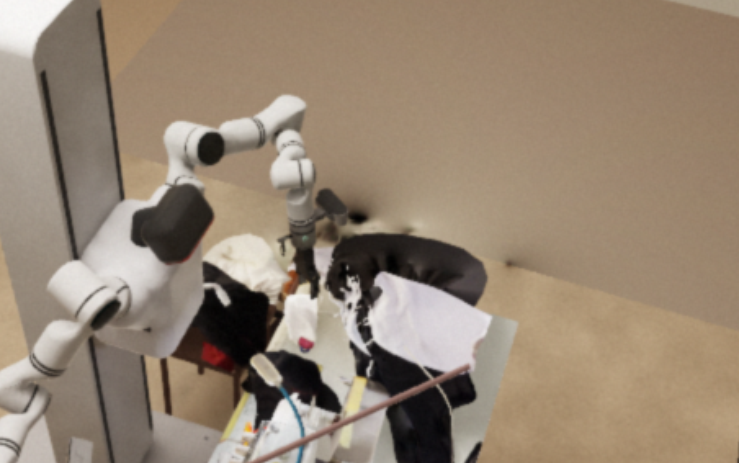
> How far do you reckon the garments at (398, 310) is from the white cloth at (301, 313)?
0.32 metres
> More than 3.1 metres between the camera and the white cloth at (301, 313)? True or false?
false
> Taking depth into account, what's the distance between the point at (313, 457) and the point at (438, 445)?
0.36 metres
